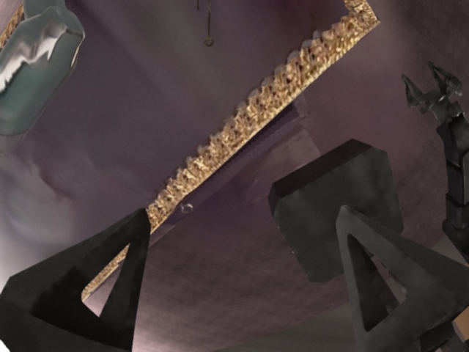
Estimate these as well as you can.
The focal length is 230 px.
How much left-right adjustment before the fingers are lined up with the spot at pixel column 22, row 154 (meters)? Estimate: 0.275 m left.
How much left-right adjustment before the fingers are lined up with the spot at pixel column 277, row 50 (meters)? Estimate: 0.028 m right.
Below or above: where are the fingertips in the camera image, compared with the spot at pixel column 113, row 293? The fingertips appear above the spot at pixel column 113, row 293 in the camera image.
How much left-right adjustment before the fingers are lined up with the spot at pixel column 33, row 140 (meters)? Estimate: 0.244 m left.
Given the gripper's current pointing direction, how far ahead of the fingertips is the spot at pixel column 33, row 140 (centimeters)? 9.8 cm or so.
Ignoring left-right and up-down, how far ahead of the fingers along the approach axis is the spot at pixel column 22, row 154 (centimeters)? Something like 9.5 cm.
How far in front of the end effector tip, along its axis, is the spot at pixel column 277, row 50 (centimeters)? 11.2 cm.
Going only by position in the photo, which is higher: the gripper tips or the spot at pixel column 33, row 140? In the photo, the spot at pixel column 33, row 140 appears higher than the gripper tips.
